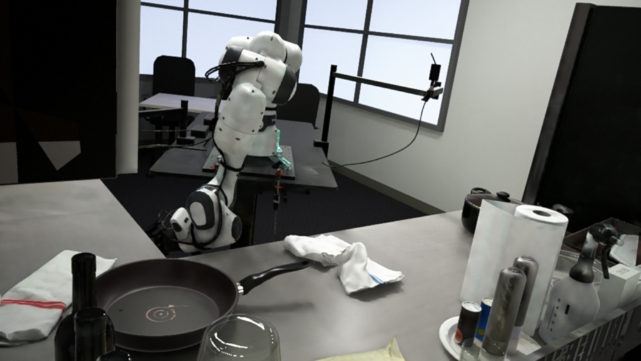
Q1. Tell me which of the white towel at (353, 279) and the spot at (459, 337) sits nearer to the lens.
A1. spot at (459, 337)

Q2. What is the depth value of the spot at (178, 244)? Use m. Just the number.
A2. 1.42

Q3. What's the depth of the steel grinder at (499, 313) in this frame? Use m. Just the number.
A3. 0.97

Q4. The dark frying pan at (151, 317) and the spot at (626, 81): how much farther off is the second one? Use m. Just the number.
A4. 0.76

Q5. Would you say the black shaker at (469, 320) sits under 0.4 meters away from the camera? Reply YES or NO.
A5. NO

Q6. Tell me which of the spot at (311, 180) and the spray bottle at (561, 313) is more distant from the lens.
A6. spot at (311, 180)

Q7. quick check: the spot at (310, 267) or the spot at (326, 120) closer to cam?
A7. spot at (310, 267)

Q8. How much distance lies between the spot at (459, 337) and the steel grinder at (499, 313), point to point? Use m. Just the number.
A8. 0.14

